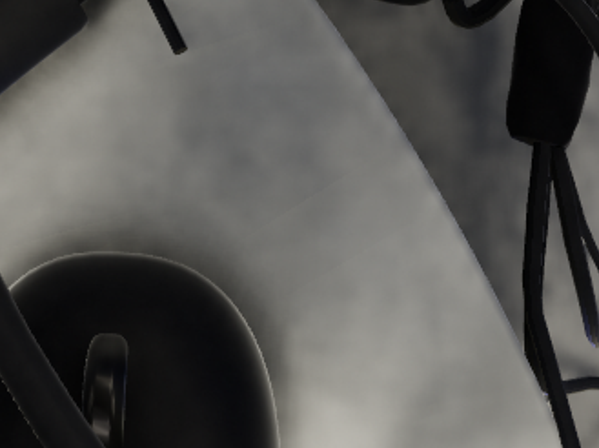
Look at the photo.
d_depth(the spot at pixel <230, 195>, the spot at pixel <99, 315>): 0.024 meters
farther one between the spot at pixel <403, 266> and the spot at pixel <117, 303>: the spot at pixel <403, 266>
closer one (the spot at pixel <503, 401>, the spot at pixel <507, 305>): the spot at pixel <503, 401>
